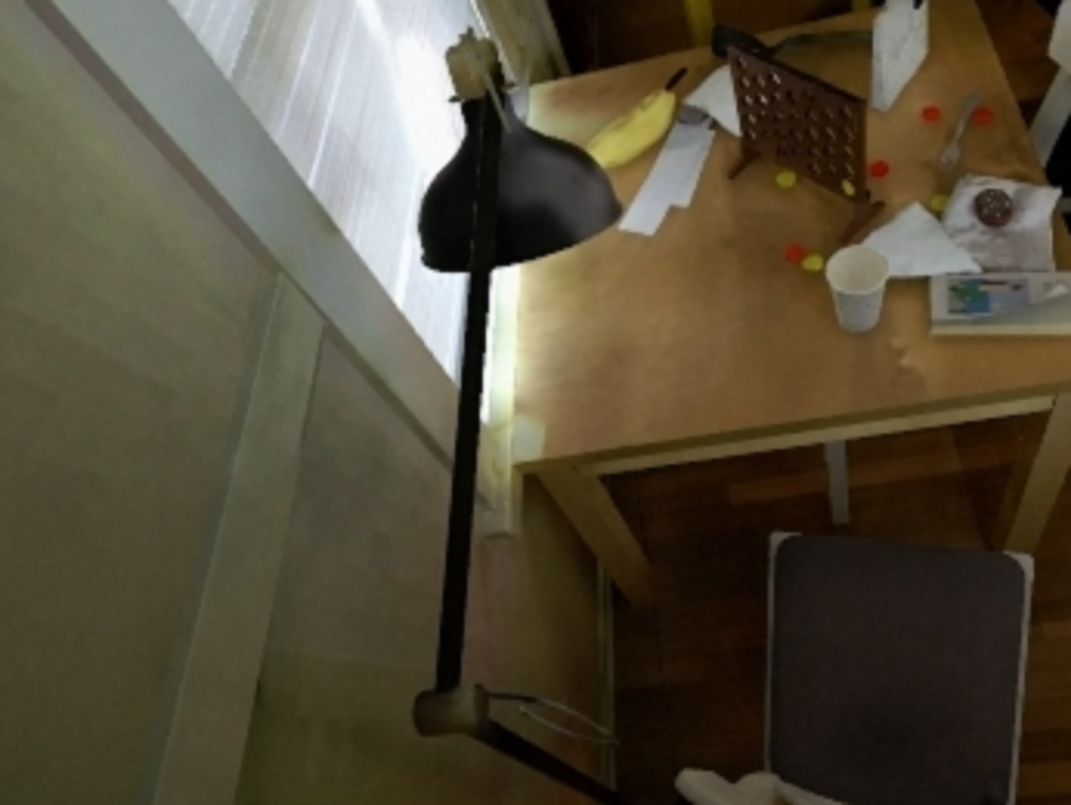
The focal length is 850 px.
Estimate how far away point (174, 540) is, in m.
0.67
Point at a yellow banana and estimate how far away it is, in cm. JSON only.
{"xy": [639, 128], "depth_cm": 156.3}
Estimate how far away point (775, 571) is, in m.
1.42
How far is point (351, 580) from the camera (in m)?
0.91
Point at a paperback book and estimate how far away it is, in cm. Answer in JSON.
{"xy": [982, 311], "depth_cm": 122.1}
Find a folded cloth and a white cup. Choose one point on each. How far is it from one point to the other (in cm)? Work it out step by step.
Folded cloth: at (992, 249), depth ≈ 128.7 cm
White cup: at (852, 267), depth ≈ 126.8 cm
Difference across the image ≈ 21.8 cm
Depth difference = 128.7 - 126.8 = 1.9 cm
Straight-line distance = √(difference across the image² + depth difference²) = √(21.8² + 1.9²) = 21.9 cm
